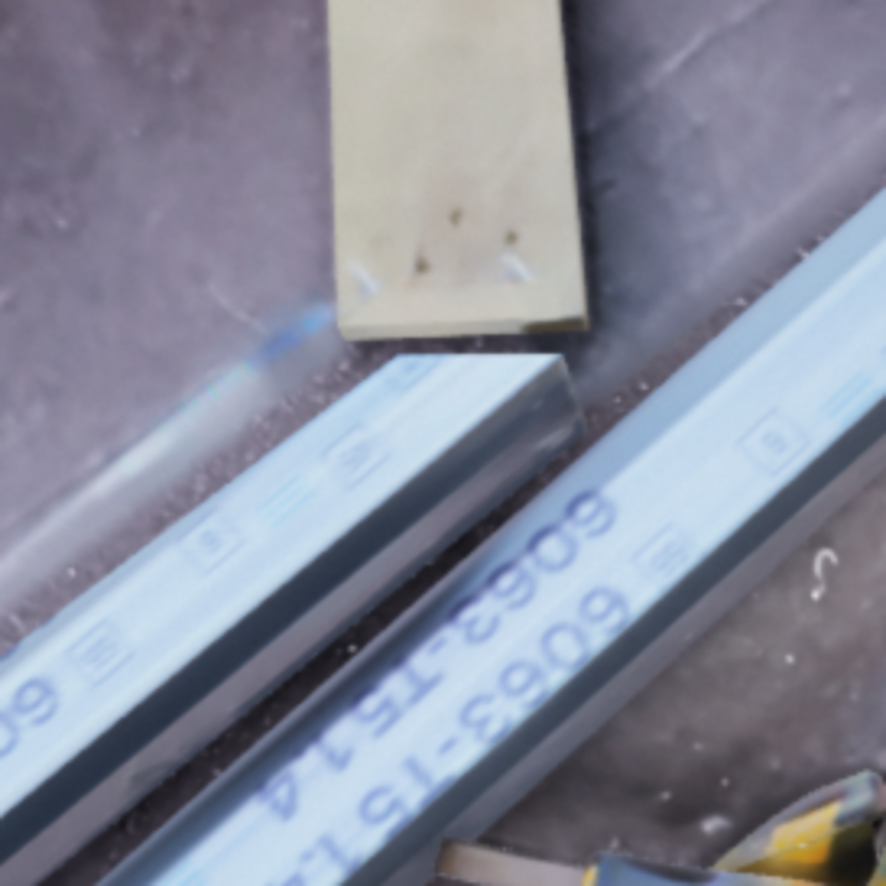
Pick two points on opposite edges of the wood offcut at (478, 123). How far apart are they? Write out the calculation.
Real size ≈ 10.6 cm
Opposite edges: (331, 133), (570, 117)
Size in pixels = √((570 − 331)² + (133 − 117)²) = 240 px
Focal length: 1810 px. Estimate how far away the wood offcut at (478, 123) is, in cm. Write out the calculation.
Depth = focal length × real size / size in pixels = 1810 × 10.6 / 240 = 79.9 cm
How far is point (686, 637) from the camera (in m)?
0.695
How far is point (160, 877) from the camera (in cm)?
65.8
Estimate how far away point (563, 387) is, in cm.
68.8
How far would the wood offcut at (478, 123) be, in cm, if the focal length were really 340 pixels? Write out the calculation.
Depth = focal length × real size / size in pixels = 340 × 10.6 / 240 = 15.0 cm
